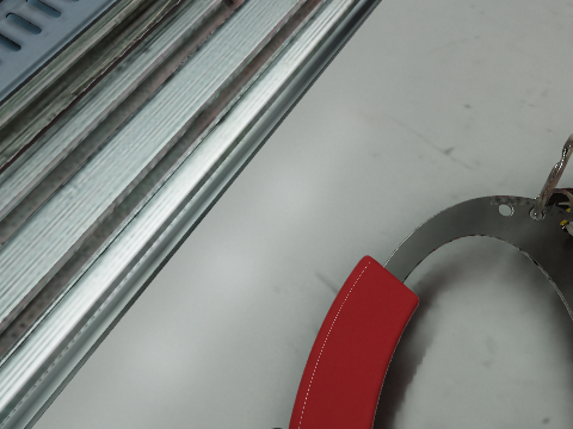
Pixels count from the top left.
which is nearer, pixel x=413, y=334 or pixel x=68, y=22
pixel x=413, y=334
Would you say pixel x=220, y=362 lies more than 3.5 inches from where the camera is? Reply YES or NO.
YES
quick q: pixel x=25, y=144 farther from cam than pixel x=327, y=288? Reply YES or NO.
YES
